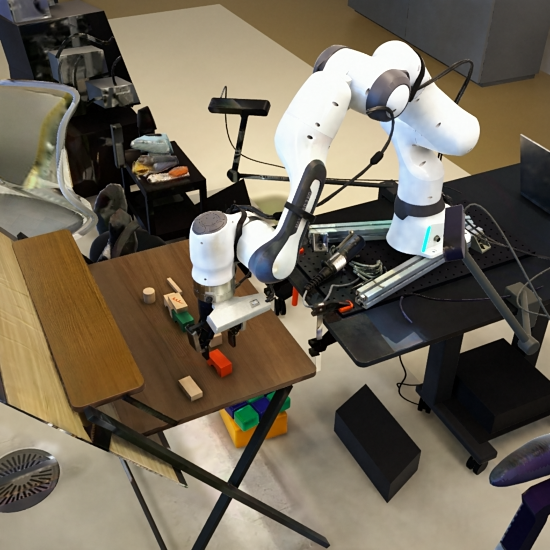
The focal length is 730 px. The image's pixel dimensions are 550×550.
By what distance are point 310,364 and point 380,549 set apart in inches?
28.78

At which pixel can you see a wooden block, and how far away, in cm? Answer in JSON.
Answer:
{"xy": [195, 393], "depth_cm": 158.1}

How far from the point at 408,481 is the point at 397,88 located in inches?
52.36

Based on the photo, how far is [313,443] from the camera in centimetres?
238.4

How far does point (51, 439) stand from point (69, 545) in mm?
417

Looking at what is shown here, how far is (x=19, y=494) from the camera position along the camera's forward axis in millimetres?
2213

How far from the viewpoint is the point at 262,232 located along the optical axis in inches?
56.56

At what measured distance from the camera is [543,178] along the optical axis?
210.0 cm

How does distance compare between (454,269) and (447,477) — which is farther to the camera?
(447,477)

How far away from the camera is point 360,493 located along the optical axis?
2.23 m

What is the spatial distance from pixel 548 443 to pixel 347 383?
1.27 m

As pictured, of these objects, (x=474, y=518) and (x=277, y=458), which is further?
(x=277, y=458)

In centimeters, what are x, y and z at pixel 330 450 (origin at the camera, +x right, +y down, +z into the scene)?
(18.0, 56.9, 236.1)

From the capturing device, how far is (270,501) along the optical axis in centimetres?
220.2

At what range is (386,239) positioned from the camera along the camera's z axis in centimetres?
202.6

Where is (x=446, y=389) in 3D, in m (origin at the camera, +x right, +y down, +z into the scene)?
(0.555, 0.372, 2.362)

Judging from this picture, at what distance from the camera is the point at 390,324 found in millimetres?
1761

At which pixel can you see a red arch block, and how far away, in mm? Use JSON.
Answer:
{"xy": [218, 359], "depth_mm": 1646}

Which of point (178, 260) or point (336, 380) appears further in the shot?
point (336, 380)
